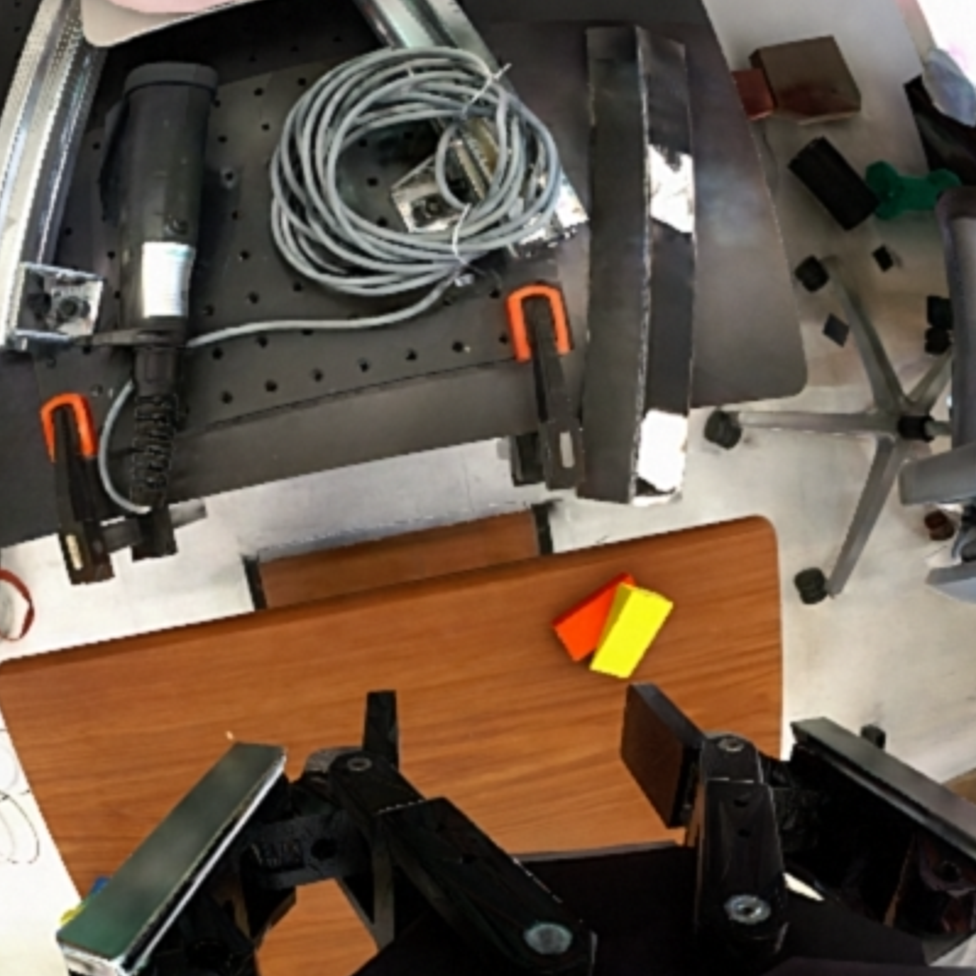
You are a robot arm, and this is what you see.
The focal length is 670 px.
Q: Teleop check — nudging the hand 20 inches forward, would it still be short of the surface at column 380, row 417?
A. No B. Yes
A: A
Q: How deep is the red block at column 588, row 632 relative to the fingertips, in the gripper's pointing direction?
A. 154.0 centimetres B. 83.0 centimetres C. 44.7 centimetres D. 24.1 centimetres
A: D
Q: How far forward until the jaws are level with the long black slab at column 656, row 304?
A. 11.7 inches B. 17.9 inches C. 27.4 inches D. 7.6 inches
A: D
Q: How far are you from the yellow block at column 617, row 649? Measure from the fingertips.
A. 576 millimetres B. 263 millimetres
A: B
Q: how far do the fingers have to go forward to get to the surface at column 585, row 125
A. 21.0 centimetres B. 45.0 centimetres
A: A
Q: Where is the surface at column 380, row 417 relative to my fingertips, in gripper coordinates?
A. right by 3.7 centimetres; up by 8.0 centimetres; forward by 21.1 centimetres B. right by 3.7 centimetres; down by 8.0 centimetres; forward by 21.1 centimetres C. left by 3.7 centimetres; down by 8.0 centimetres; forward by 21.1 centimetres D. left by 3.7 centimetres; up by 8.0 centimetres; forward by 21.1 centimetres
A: D
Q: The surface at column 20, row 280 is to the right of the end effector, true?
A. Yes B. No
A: B
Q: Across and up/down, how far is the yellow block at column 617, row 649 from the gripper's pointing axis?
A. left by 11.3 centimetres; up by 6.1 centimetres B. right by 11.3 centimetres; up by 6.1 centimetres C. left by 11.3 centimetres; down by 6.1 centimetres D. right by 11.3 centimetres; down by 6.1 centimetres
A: D
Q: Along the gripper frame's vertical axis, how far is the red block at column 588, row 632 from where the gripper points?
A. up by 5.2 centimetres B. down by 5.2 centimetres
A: B
